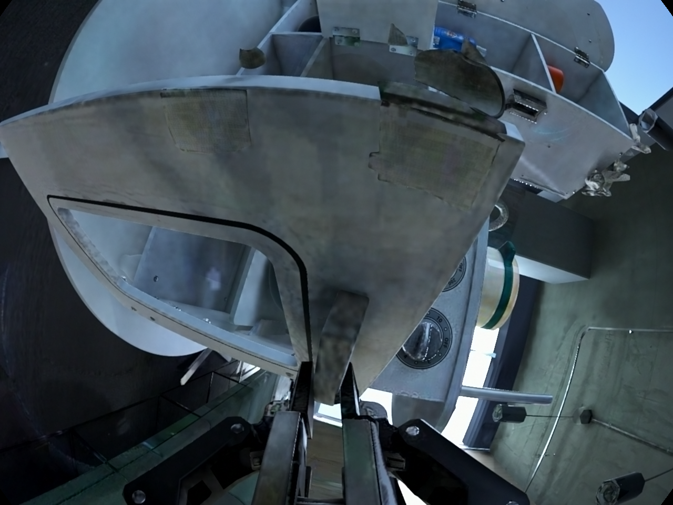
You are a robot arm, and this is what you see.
**Find how much deeper the surface at (372,298) is than the surface at (369,137) in this image. In metres, please. Return JSON.**
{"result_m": 0.044}

**Camera distance of the surface at (481,306) in metres? Return JSON.**
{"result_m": 0.329}

**Let me check the distance from the surface at (369,137) to the surface at (290,462). In metres, please. Return JSON.**
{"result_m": 0.090}

